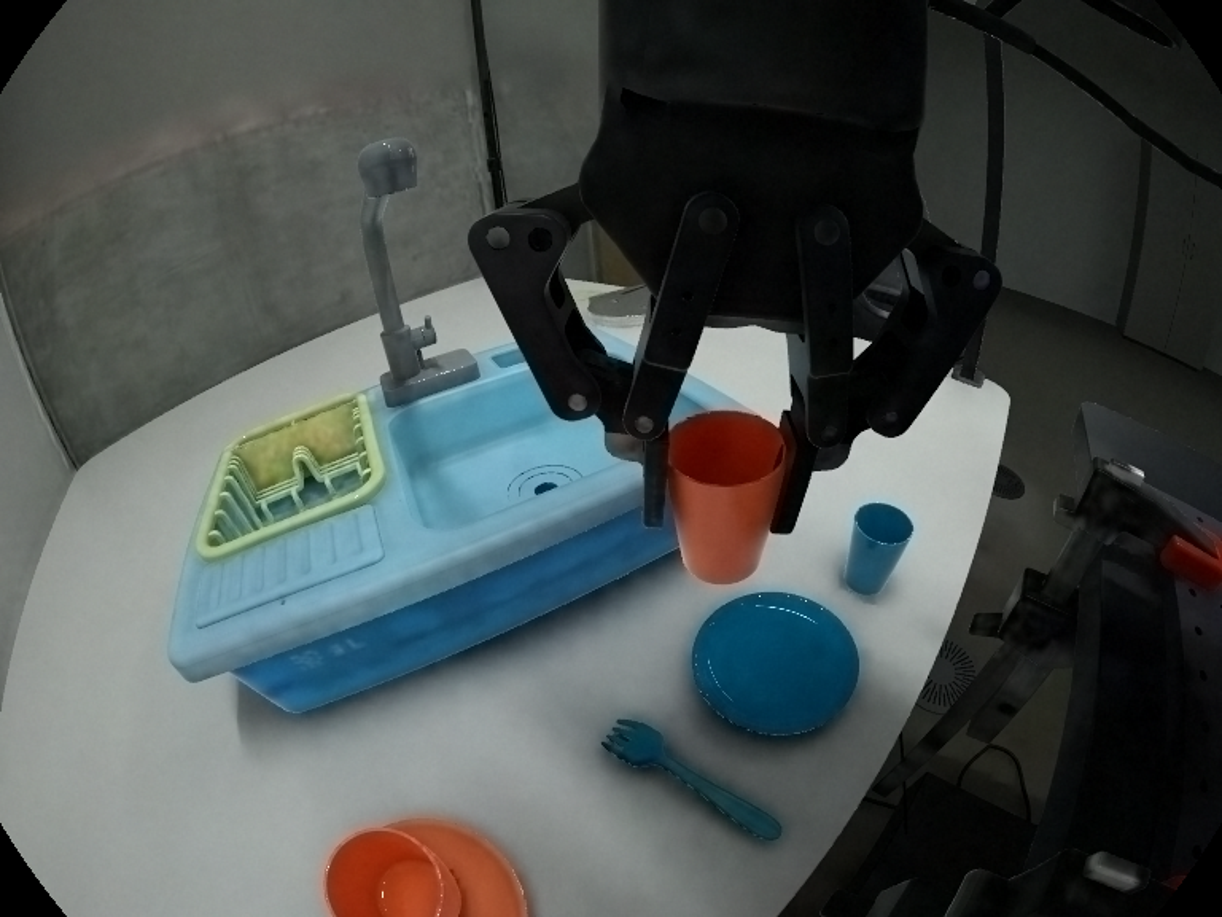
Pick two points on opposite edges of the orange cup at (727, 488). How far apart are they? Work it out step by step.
True size ≈ 6.2 cm
Endpoints: (727, 410), (727, 584)
Size in pixels = 584 - 410 = 174 px
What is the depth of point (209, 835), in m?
0.160
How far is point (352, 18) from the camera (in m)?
0.679
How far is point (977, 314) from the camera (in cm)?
9.9
